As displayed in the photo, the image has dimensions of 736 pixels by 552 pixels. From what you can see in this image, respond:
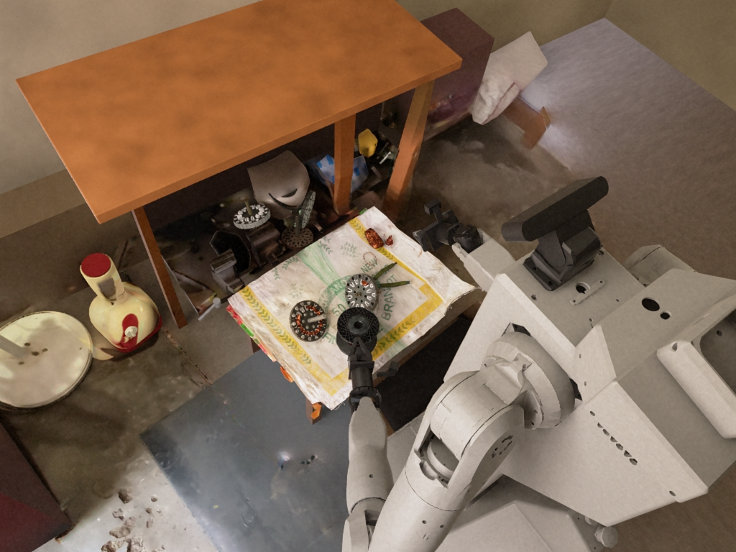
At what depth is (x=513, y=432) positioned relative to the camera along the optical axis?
81.6 centimetres

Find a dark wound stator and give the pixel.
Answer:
(305,322)

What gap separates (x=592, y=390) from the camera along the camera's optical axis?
735mm

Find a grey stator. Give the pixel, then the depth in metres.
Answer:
(364, 297), 1.715 metres

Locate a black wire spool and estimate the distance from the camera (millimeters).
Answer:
(349, 320), 1621 millimeters

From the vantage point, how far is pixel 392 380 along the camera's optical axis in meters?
1.87

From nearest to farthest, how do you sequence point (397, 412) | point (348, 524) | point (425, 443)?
point (425, 443)
point (348, 524)
point (397, 412)

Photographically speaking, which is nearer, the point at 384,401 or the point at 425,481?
the point at 425,481

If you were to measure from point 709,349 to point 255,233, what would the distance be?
141.8cm

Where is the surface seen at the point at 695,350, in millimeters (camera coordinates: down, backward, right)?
(86, -657, 377)

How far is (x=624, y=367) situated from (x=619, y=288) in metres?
0.20

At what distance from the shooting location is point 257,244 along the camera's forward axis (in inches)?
72.64

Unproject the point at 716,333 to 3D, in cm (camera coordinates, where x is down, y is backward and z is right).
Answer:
(7.4, -73.1, 44.7)

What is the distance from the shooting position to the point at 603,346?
71.8 centimetres

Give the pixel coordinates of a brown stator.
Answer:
(293, 238)

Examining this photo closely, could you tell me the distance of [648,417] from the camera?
66.8 centimetres

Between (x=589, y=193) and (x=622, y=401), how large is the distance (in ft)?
0.99

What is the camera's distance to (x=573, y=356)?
2.615 feet

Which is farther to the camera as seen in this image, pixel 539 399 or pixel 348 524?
pixel 348 524

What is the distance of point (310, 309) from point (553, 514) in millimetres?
851

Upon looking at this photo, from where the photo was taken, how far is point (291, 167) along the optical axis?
2.01 metres
